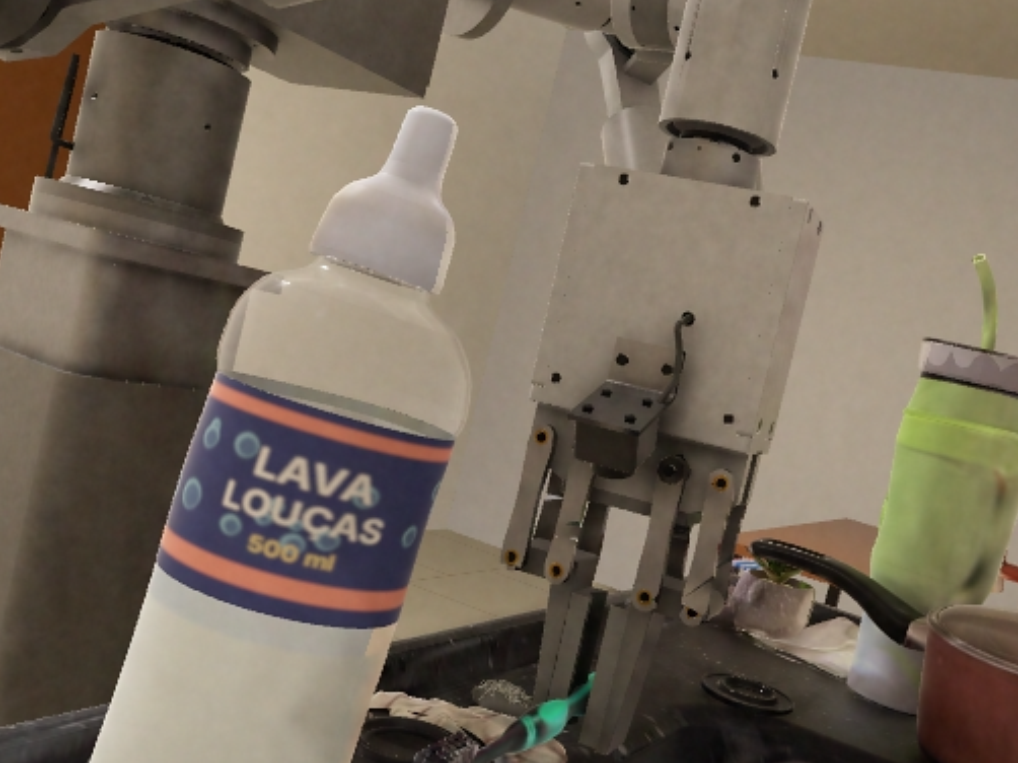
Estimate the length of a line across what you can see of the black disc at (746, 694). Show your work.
True size ≈ 6.5 cm
Edges: (701, 679), (792, 709)
Size in the image = √((792 − 701)² + (709 − 679)²) = 96 px
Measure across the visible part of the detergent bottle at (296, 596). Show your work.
True size ≈ 5.7 cm
Edges: (158, 550), (395, 630)
Size in the image = √((395 − 158)² + (630 − 550)²) = 250 px
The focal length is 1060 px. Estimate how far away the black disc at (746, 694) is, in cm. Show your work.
Depth = focal length × true size ÷ size in the image = 1060 × 6.5 ÷ 96 = 71.8 cm
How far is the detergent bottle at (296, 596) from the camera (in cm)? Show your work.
Depth = focal length × true size ÷ size in the image = 1060 × 5.7 ÷ 250 = 24.2 cm
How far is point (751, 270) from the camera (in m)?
0.38
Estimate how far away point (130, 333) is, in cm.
69.1
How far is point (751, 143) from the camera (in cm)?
41.1
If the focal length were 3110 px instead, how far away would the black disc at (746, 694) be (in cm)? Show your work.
Depth = focal length × true size ÷ size in the image = 3110 × 6.5 ÷ 96 = 210.6 cm
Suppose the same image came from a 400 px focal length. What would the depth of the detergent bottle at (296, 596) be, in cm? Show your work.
Depth = focal length × true size ÷ size in the image = 400 × 5.7 ÷ 250 = 9.1 cm
